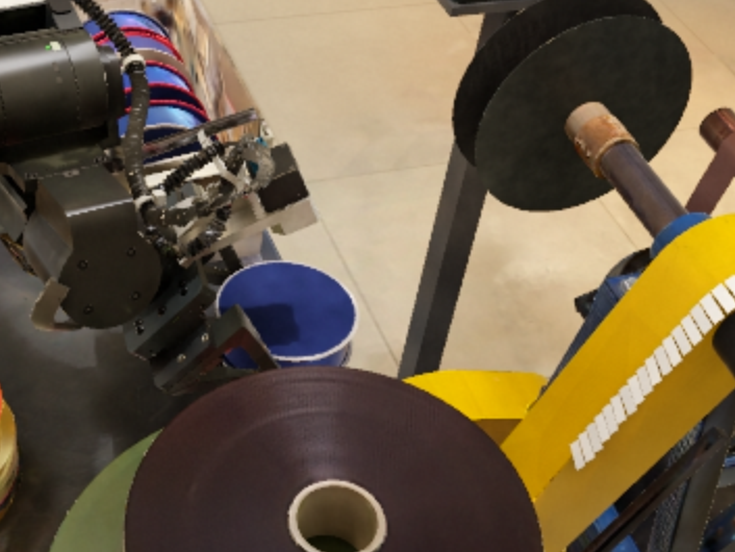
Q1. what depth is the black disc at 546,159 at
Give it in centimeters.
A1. 112.2 centimetres.

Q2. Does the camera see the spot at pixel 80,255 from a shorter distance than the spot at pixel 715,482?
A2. Yes.

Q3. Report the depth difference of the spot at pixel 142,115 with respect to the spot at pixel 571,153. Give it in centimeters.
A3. -47.2 centimetres.

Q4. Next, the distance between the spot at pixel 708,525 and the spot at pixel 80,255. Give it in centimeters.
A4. 97.0 centimetres.

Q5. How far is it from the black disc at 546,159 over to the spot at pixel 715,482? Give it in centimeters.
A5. 37.9 centimetres.

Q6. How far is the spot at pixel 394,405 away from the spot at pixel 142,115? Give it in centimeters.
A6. 21.1 centimetres.

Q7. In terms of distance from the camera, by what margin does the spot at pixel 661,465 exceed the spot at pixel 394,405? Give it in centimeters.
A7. 96.0 centimetres.

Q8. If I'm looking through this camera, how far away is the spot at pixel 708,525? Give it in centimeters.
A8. 137.5 centimetres.

